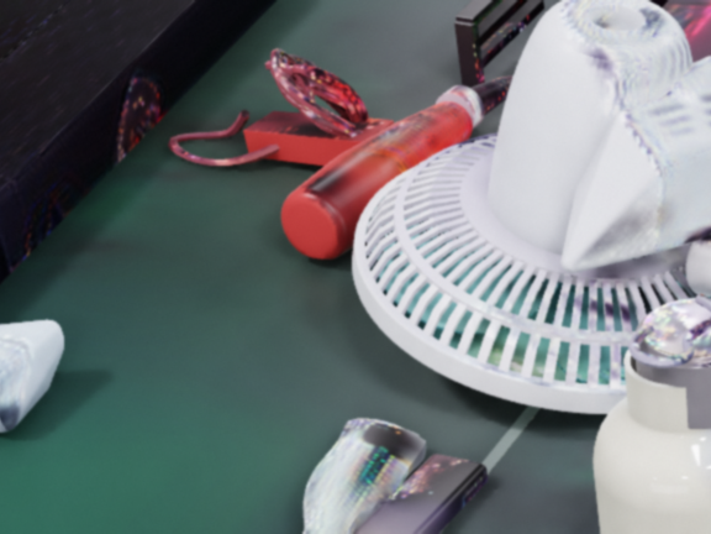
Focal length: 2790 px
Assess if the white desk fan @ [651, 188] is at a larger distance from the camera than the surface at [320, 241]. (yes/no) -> no
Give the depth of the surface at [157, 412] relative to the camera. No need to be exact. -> about 1.3 meters
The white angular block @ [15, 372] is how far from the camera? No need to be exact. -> about 1.3 meters
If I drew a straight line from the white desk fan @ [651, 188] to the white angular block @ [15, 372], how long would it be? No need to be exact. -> about 0.3 meters
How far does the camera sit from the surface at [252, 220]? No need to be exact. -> about 1.5 meters
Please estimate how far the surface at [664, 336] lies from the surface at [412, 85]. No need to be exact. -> about 0.5 meters
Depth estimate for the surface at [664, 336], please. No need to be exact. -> about 1.1 meters
